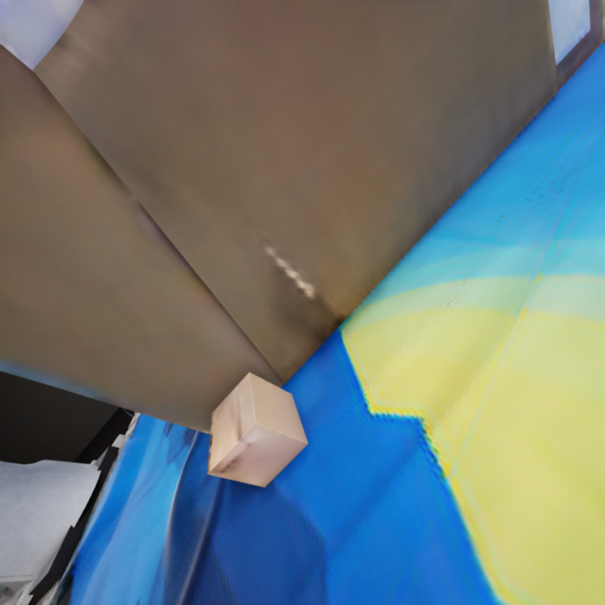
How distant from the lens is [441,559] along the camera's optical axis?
9.0cm

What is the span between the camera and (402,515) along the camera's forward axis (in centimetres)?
10.6

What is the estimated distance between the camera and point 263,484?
0.549 feet

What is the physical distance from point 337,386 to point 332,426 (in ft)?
0.09

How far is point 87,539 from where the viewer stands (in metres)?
0.30

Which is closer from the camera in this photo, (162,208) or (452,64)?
(162,208)

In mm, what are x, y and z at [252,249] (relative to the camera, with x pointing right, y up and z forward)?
(-33, 35, 150)

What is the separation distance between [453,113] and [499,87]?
4.2 centimetres

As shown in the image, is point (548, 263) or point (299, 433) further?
point (299, 433)

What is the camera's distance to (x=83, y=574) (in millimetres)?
281

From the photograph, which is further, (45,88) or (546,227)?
(546,227)

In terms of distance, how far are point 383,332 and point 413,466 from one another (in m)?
0.08

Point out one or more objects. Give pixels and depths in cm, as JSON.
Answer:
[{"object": "wooden block", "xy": [241, 449], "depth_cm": 14.7}]

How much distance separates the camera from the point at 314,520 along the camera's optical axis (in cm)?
13.2

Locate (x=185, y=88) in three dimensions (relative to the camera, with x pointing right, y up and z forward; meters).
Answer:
(-0.054, 0.099, 0.106)

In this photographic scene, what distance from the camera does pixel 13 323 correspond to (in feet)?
0.45

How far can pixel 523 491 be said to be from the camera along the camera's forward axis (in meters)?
0.09

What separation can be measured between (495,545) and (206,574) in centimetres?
18.6
